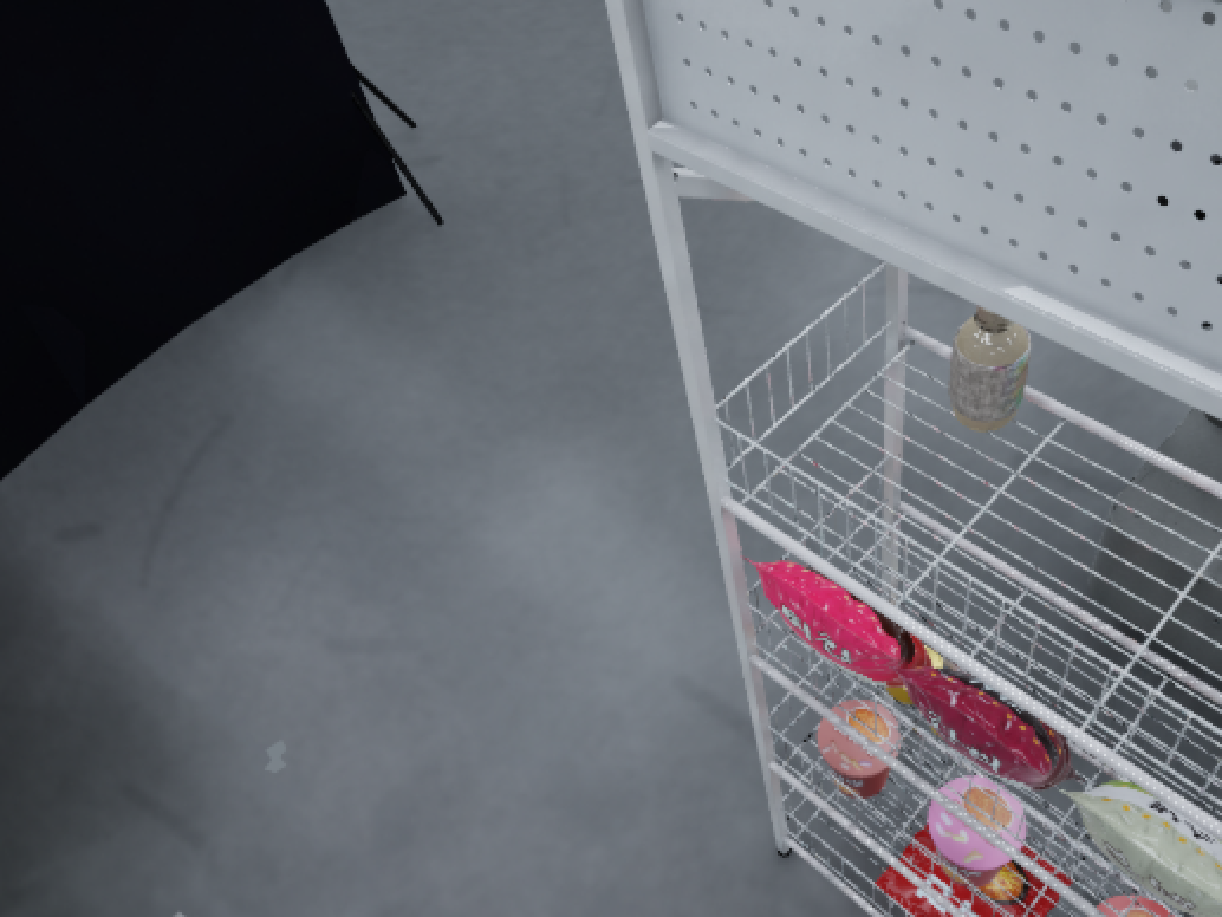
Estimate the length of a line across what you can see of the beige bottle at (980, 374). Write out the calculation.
Actual size ≈ 6.2 cm
Edges: (950, 370), (1025, 382)
Apparent size = √((1025 − 950)² + (382 − 370)²) = 76 px
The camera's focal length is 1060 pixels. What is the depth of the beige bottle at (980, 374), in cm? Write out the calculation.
Distance = focal length × actual size ÷ apparent size = 1060 × 6.2 ÷ 76 = 86.5 cm
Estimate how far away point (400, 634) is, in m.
1.880
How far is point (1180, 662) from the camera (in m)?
1.707
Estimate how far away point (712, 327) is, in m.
2.300
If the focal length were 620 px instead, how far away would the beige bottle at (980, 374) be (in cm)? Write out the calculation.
Distance = focal length × actual size ÷ apparent size = 620 × 6.2 ÷ 76 = 50.6 cm
